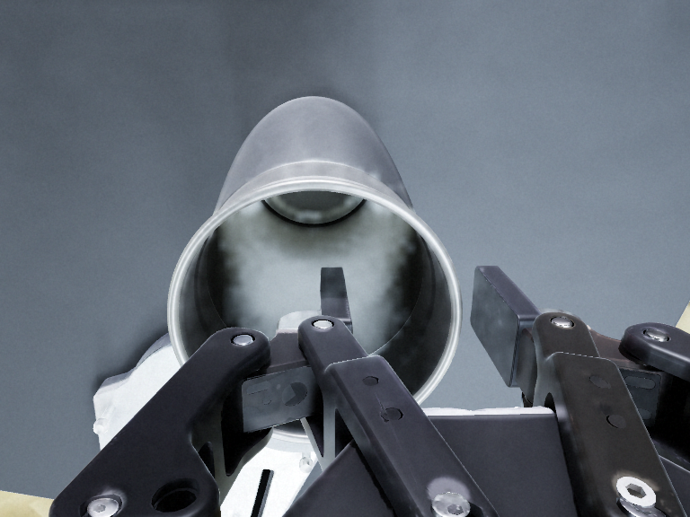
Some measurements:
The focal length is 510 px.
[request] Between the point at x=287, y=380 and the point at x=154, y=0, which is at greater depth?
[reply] point at x=154, y=0
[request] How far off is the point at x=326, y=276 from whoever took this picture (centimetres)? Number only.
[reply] 15.5
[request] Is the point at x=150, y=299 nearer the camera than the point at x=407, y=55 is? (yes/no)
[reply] no
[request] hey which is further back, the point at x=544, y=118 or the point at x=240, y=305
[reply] point at x=544, y=118
